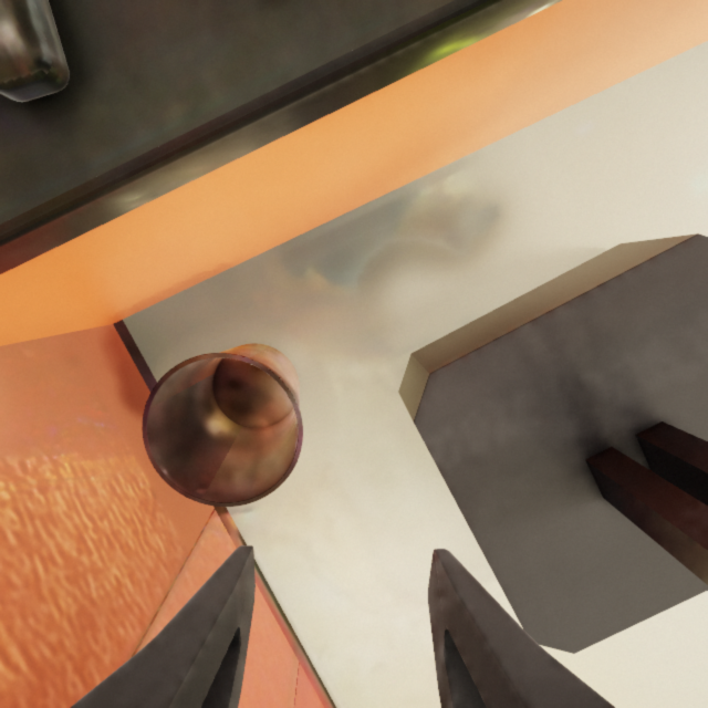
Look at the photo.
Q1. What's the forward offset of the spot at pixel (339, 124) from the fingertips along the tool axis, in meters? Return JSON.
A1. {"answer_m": 0.317}

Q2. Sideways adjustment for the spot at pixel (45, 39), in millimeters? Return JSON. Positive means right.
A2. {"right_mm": -107}

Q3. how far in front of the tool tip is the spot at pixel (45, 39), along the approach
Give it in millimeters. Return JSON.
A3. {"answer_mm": 123}

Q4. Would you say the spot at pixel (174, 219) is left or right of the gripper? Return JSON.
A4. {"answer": "left"}

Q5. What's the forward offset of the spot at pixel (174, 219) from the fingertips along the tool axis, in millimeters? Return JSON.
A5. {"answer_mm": 341}

